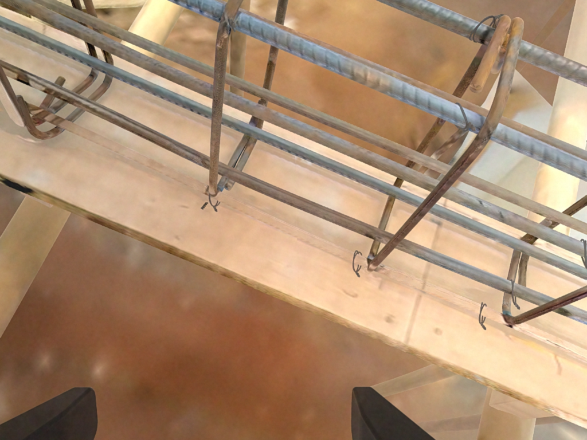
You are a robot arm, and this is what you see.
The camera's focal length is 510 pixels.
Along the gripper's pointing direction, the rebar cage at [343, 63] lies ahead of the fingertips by 22.6 cm.
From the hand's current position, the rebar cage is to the right.
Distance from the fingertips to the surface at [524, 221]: 31.9 cm.
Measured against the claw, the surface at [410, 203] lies right.
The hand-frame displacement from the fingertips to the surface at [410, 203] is 13.6 cm right, 3.5 cm down and 42.3 cm forward.
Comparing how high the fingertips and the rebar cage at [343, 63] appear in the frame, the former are lower.
